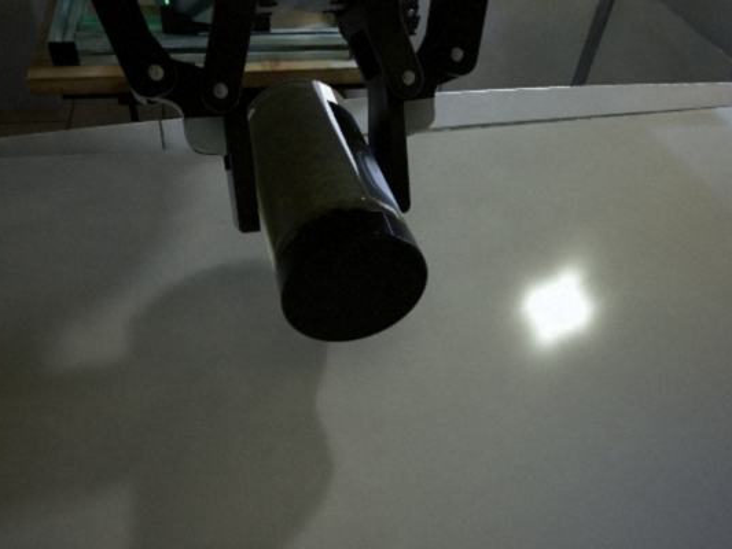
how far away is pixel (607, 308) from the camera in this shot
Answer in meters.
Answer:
about 0.258 metres
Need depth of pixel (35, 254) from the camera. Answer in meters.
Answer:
about 0.246 metres
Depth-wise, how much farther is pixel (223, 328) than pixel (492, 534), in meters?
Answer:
about 0.046 metres
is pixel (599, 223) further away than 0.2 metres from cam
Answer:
yes
